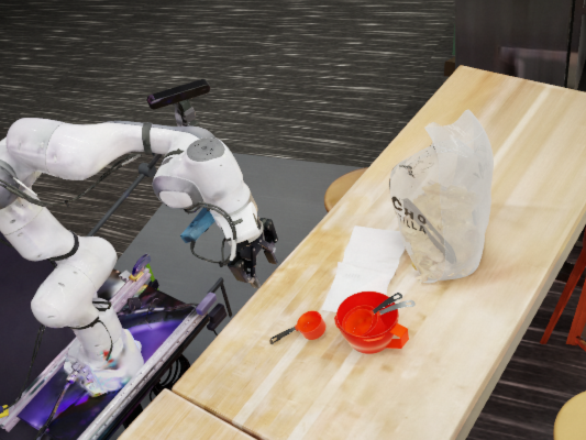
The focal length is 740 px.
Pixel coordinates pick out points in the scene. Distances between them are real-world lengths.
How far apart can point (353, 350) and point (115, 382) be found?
63.7cm

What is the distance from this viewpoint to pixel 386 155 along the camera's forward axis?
87.50 inches

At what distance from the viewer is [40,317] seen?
1.64 m

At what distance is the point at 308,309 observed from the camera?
1793 millimetres

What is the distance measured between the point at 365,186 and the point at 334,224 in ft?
0.59

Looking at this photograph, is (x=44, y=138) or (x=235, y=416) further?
(x=235, y=416)

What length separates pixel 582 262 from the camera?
2.43 m

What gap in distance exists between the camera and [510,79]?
2.44 m

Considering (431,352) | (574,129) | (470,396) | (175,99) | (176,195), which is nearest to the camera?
(176,195)

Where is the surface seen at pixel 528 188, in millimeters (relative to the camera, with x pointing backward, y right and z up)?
(-2014, 635, 85)

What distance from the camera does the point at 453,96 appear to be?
2.42 m

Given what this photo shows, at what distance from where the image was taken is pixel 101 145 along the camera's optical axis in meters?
1.45

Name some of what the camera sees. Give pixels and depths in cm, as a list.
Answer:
- large red scoop (376, 329): 163.8 cm
- red bowl (398, 330): 160.9 cm
- measuring cup (310, 326): 174.0 cm

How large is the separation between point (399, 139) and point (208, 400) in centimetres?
105.2

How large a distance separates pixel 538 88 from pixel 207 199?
141.4cm

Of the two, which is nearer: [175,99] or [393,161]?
[175,99]

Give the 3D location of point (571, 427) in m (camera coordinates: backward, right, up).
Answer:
(-1.798, 0.670, -0.499)

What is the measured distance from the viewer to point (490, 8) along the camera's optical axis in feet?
8.43
